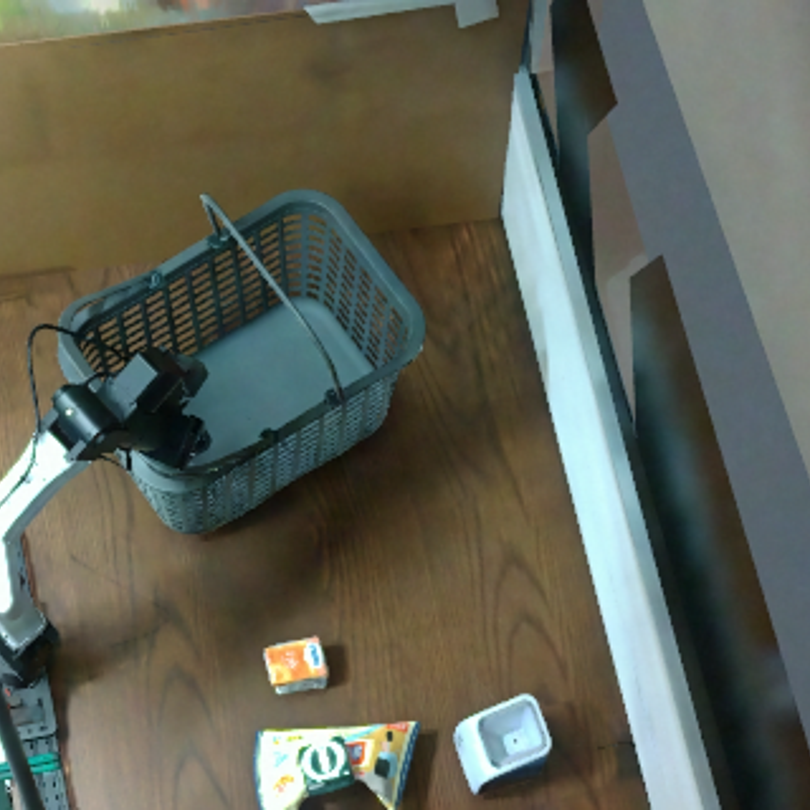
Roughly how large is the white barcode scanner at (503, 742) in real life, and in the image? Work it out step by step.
Real size ≈ 10.5 cm
Edges: (491, 706), (517, 784)
Size in pixels = √((517 - 491)² + (784 - 706)²) = 82 px
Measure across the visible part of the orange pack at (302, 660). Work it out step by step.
Real size ≈ 7.4 cm
Edges: (268, 667), (323, 656)
Size in pixels = √((323 - 268)² + (667 - 656)²) = 56 px
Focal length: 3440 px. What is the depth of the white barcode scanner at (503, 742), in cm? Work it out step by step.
Depth = focal length · real size / size in pixels = 3440 · 10.5 / 82 = 440.5 cm
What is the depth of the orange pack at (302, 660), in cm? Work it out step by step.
Depth = focal length · real size / size in pixels = 3440 · 7.4 / 56 = 454.6 cm
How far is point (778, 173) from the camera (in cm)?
312.2
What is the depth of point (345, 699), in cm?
453.0
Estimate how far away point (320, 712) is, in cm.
452.2
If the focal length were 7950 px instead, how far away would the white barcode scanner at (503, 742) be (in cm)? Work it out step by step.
Depth = focal length · real size / size in pixels = 7950 · 10.5 / 82 = 1018.0 cm
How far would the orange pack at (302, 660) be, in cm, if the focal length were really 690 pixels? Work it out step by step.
Depth = focal length · real size / size in pixels = 690 · 7.4 / 56 = 91.2 cm
